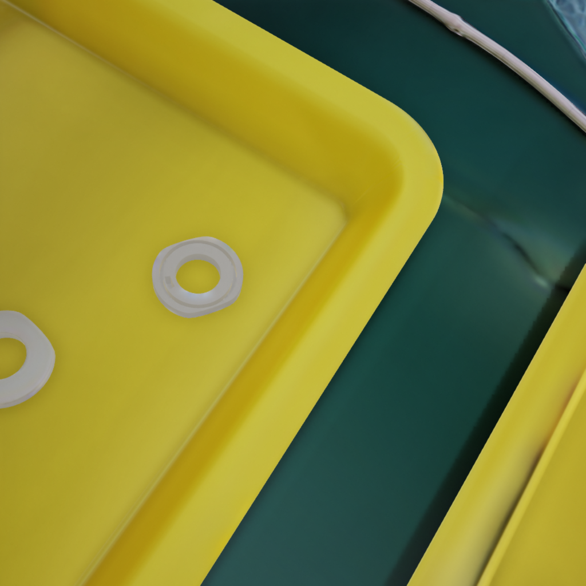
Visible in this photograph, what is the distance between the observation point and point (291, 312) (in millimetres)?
181

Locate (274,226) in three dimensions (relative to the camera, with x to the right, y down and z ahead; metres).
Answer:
(-0.006, -0.022, 0.204)

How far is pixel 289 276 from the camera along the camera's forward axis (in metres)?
0.197

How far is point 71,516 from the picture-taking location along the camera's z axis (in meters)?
0.157

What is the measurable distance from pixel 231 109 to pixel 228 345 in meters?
0.083

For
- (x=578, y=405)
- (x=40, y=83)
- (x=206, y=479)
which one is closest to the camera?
(x=206, y=479)

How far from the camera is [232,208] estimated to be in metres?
0.205

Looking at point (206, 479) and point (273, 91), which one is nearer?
point (206, 479)

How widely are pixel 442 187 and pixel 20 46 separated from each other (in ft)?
0.513

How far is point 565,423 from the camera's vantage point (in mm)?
176

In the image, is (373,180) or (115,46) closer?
(373,180)

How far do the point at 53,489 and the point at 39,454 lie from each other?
0.033 feet

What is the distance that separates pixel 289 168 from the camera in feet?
0.704

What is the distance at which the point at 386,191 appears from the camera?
19.2 centimetres

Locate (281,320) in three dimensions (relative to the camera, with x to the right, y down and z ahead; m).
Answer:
(-0.003, 0.008, 0.183)

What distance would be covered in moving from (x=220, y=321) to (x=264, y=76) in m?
0.080

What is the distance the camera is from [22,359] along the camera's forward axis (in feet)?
0.568
